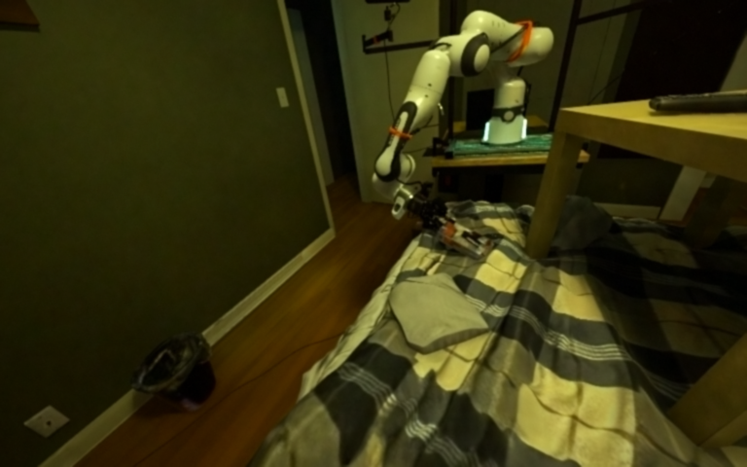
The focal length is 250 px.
Checking the waste bin near (167,372) against the book near (475,249), the farther from the camera turns out to be the waste bin.
The z-distance from the camera to the folded cloth near (434,315) is 0.572 metres.
The distance between the lens and the black remote control near (713,100) is 0.437 metres.
